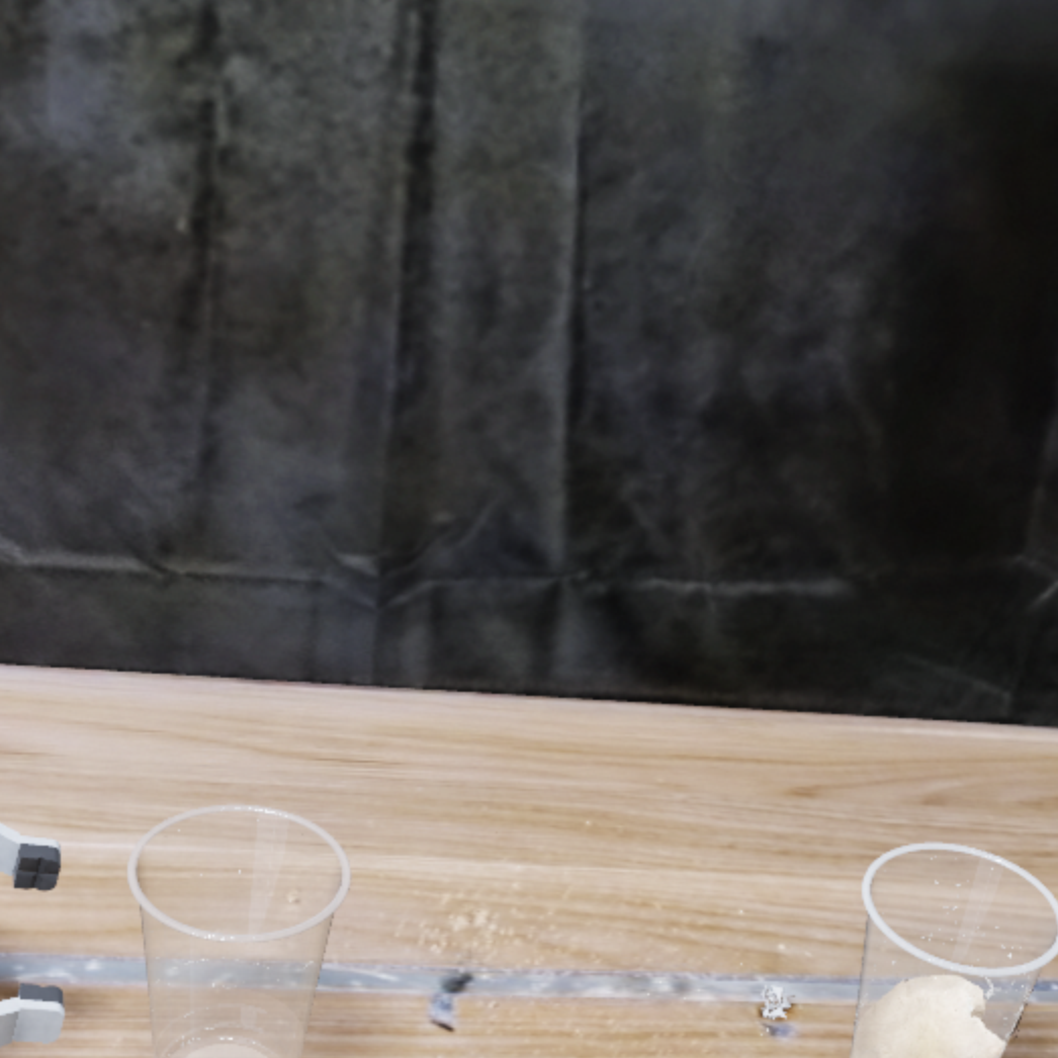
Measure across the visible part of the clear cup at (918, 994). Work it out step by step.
Real size: about 8.2 cm
Endpoints: (855, 990), (1033, 1004)
Size in the image = sqrt((1033 - 855)^2 + (1004 - 990)^2) = 179 px
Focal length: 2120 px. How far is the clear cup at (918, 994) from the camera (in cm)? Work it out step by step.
Depth = focal length * real size / size in the image = 2120 * 8.2 / 179 = 97.1 cm
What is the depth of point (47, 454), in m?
1.176
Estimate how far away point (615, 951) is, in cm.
110.0
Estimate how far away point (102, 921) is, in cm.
106.0
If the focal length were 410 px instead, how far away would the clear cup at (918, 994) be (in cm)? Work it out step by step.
Depth = focal length * real size / size in the image = 410 * 8.2 / 179 = 18.8 cm
